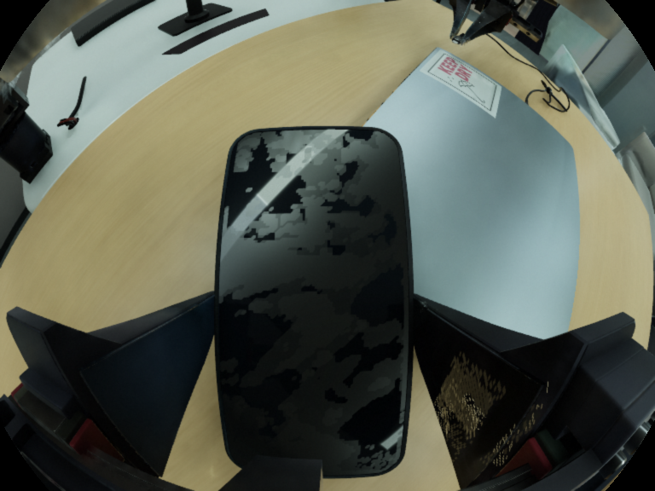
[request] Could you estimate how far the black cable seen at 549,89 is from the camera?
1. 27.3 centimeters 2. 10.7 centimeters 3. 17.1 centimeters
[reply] 1.
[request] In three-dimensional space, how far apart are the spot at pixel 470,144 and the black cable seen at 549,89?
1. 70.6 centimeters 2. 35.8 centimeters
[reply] 2.
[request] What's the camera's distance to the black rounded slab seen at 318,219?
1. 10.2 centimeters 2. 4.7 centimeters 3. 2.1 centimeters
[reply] 1.
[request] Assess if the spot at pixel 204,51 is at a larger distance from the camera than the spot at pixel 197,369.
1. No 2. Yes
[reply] 2.
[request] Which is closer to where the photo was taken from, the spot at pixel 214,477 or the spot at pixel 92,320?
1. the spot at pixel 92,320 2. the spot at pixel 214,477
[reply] 2.
